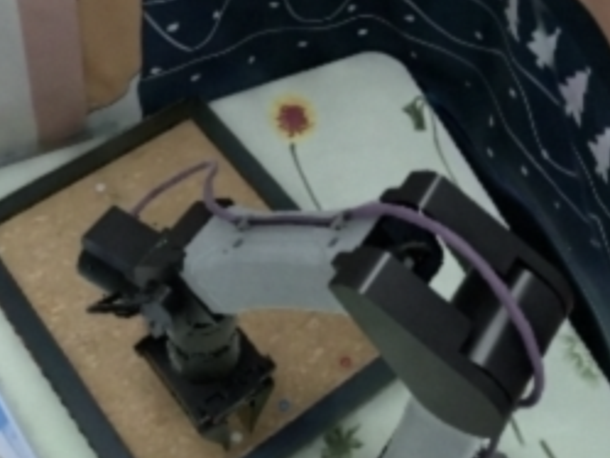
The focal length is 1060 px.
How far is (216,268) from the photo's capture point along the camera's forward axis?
0.698m

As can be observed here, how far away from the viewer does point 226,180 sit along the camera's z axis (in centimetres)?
112.7

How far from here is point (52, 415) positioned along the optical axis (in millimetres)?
1001

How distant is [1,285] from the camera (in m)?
1.051

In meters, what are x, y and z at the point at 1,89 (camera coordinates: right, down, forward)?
(-0.293, -0.137, 1.033)

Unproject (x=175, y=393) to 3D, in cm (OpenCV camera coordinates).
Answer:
(-10.5, 13.2, 89.6)

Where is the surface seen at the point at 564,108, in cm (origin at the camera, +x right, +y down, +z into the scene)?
(24.5, -11.3, 97.6)

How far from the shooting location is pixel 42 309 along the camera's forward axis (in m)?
1.044

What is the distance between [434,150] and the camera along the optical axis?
1.166 meters

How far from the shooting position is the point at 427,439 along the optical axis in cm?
69.9

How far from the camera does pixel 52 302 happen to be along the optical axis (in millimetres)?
1048

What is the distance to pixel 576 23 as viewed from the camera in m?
0.911
